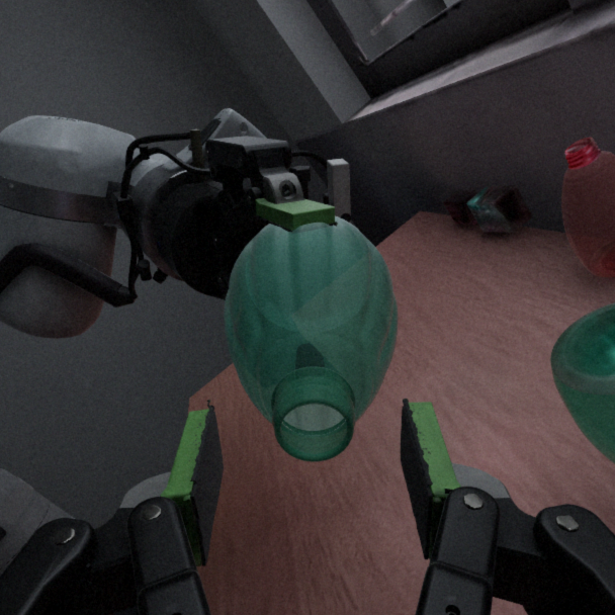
Prompt: farther from camera: the teal empty bottle at pixel <341, 331> or the small block at pixel <493, 204>?
Response: The small block

Prompt: If I'm looking through this camera, how far away is the spot at <95, 145>? Don't use digits.
Response: Thirty-eight centimetres

Prompt: Which is the more distant of the spot at <542, 532> and the spot at <281, 217>?
Response: The spot at <281, 217>

